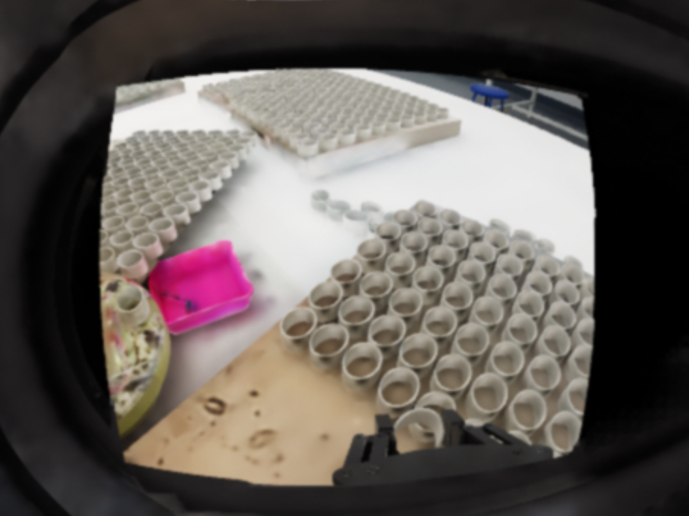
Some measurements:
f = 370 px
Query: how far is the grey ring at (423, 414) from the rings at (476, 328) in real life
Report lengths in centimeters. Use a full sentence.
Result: Between the rings at (476, 328) and the grey ring at (423, 414), the distance is 11.9 centimeters.
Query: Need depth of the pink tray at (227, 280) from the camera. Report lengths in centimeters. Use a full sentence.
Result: The pink tray at (227, 280) sits 40.4 centimeters from the camera.
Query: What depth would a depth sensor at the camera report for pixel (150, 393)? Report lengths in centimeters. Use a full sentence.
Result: The scene depth at pixel (150, 393) is 24.9 centimeters.
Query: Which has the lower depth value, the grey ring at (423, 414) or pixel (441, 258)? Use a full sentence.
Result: Of pixel (441, 258) and the grey ring at (423, 414), the one nearer the lens is the grey ring at (423, 414).
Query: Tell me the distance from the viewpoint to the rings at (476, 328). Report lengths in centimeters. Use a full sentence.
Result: From the lens, the rings at (476, 328) are about 29.3 centimeters away.
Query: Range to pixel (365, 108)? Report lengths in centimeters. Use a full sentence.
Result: From where the picture was taken, pixel (365, 108) is about 71.3 centimeters away.
